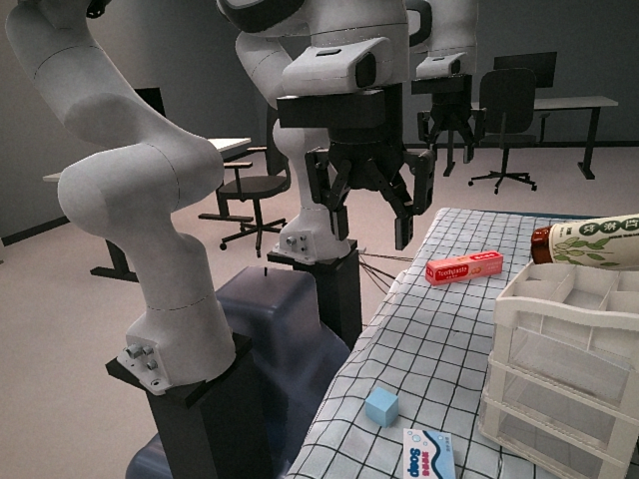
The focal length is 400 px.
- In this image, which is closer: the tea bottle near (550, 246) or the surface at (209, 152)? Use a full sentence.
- Of the surface at (209, 152) and the tea bottle near (550, 246), the one nearer the lens is the tea bottle near (550, 246).
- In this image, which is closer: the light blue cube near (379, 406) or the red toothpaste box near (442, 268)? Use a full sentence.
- Of the red toothpaste box near (442, 268) and the light blue cube near (379, 406), the one nearer the lens is the light blue cube.
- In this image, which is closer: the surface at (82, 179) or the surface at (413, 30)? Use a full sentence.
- Of the surface at (413, 30) and the surface at (82, 179), the one nearer the lens is the surface at (82, 179).
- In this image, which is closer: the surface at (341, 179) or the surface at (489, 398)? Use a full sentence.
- Of the surface at (489, 398) and the surface at (341, 179), the one nearer the lens is the surface at (341, 179).
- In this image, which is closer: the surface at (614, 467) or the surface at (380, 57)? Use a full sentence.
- Of the surface at (380, 57) and the surface at (614, 467), the one nearer the lens is the surface at (380, 57).
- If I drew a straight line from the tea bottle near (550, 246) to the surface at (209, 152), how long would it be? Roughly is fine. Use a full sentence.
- As the crow flies, the tea bottle near (550, 246) to the surface at (209, 152) is 20in.
